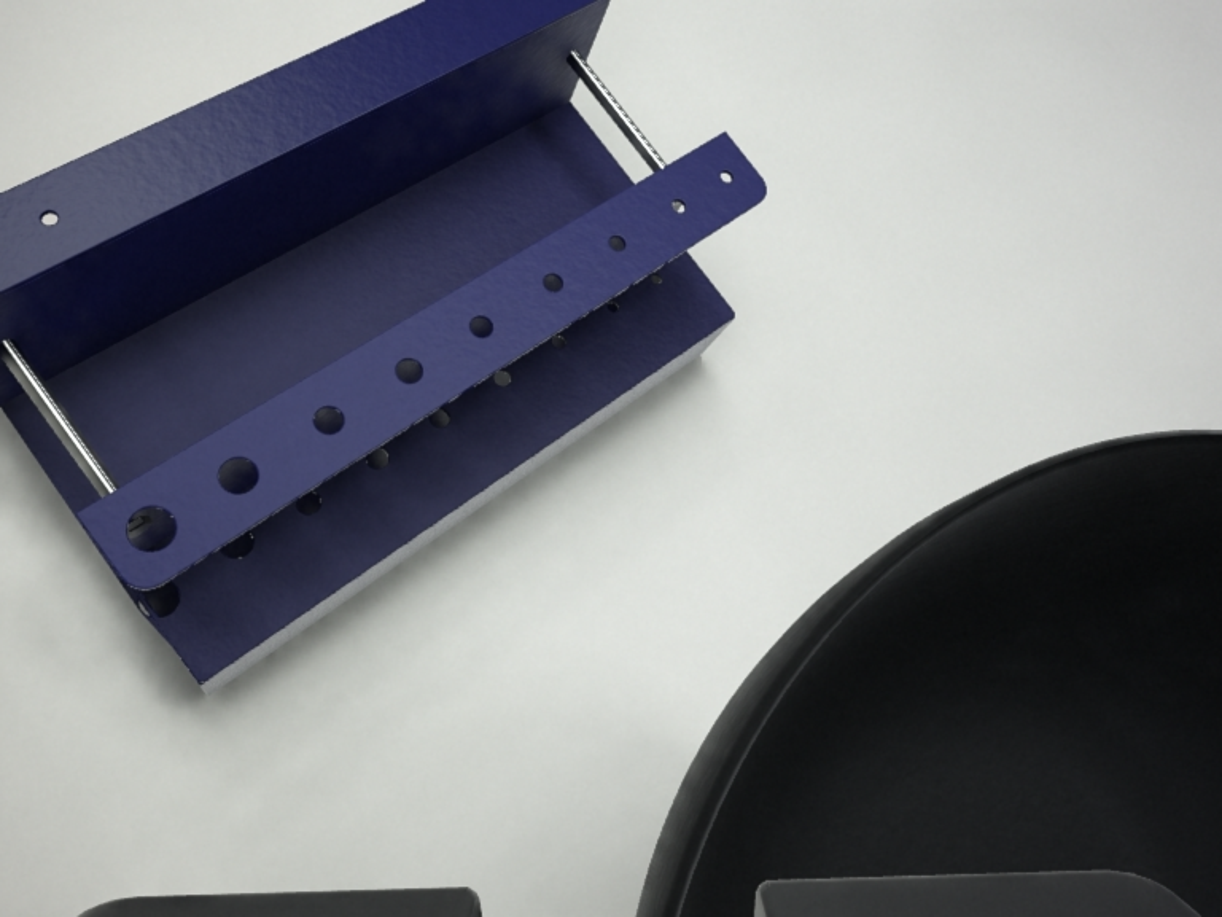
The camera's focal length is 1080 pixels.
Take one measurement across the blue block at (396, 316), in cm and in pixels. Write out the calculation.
True size ≈ 12.1 cm
Edge pixels: (236, 86), (513, 483)
Apparent size = √((513 - 236)² + (483 - 86)²) = 484 px
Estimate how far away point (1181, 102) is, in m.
0.465
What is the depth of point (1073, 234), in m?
0.427
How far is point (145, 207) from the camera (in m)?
0.242
